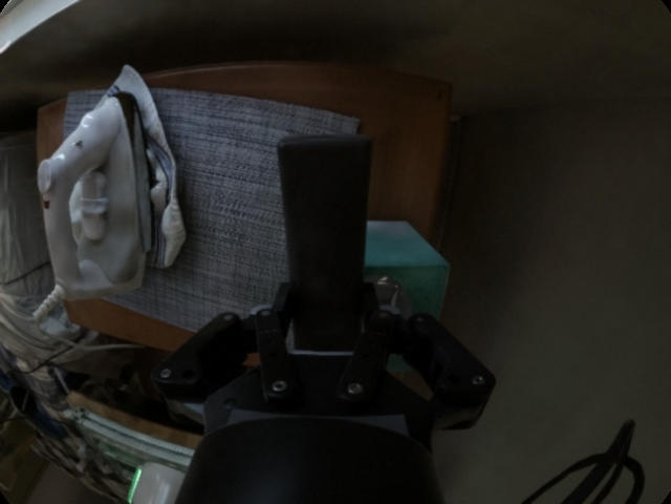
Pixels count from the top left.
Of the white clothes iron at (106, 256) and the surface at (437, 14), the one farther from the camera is the white clothes iron at (106, 256).
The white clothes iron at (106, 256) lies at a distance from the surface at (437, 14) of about 461 mm.
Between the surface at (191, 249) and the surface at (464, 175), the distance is 758 mm.
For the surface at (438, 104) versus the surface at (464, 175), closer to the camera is the surface at (438, 104).
